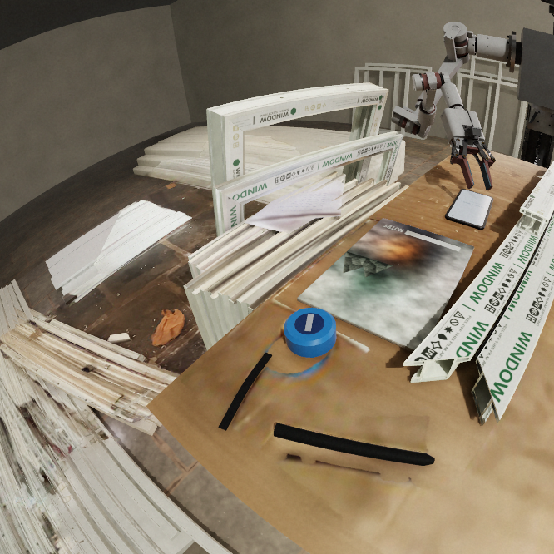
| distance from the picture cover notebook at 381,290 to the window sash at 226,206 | 33.6 cm |
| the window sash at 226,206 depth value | 59.9 cm |
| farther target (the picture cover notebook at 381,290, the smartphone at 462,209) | the smartphone |
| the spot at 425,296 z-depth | 39.2 cm |
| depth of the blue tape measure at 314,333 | 34.3 cm |
